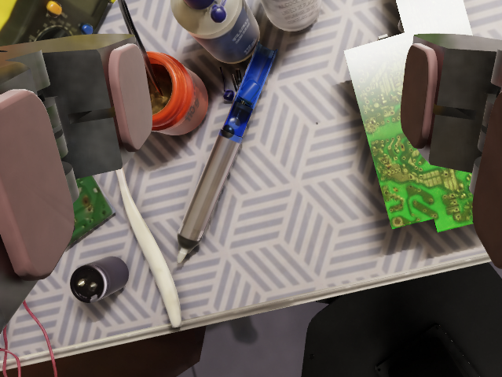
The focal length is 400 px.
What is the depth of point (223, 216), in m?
0.379
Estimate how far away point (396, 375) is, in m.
0.857
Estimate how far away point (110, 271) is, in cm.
36.0
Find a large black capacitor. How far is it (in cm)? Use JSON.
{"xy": [102, 285], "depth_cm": 34.9}
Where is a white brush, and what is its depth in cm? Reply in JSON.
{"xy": [172, 296], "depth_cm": 37.5}
